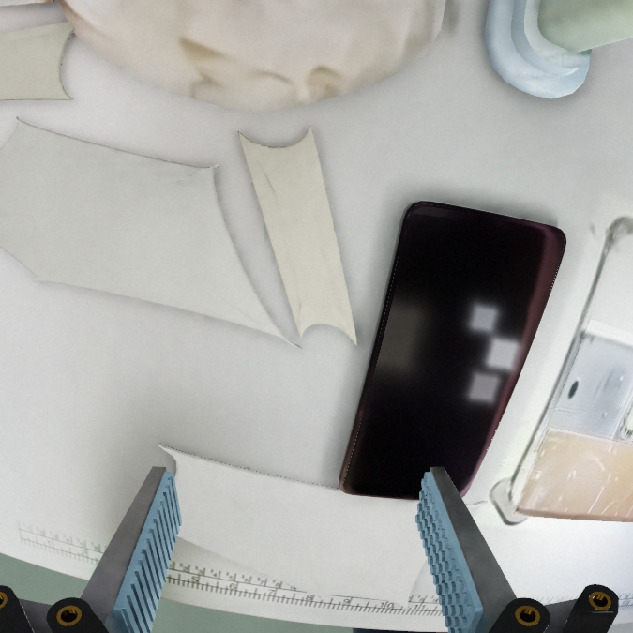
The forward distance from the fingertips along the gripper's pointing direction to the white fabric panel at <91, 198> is 69 mm.
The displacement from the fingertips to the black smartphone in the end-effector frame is 64 mm right, 12 mm up and 61 mm forward.
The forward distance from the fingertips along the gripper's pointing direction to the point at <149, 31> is 36 mm.
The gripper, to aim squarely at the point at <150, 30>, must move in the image up.
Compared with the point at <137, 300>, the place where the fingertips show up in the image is lower.
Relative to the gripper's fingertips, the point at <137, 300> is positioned 75 mm left, 46 mm up and 72 mm forward.
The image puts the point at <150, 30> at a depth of 141 mm.
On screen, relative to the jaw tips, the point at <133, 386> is higher.
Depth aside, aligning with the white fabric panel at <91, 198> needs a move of 93 mm left and 96 mm up.
